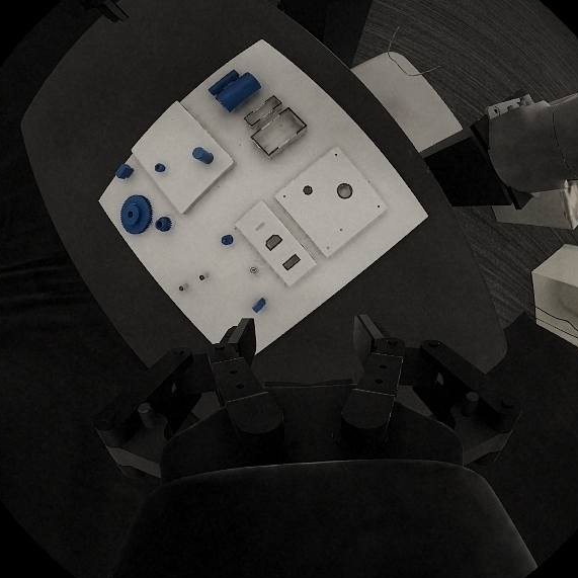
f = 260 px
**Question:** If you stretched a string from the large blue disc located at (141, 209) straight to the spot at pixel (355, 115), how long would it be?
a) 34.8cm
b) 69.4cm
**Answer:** a) 34.8cm

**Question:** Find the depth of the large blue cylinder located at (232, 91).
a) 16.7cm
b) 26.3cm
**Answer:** b) 26.3cm

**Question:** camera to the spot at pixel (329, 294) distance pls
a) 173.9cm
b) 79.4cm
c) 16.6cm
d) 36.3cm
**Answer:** d) 36.3cm

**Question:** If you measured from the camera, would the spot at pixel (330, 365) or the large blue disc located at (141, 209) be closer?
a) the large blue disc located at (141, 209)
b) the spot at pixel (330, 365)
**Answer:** a) the large blue disc located at (141, 209)

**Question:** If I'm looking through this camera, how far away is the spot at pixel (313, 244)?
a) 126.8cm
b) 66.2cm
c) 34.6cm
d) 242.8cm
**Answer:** c) 34.6cm

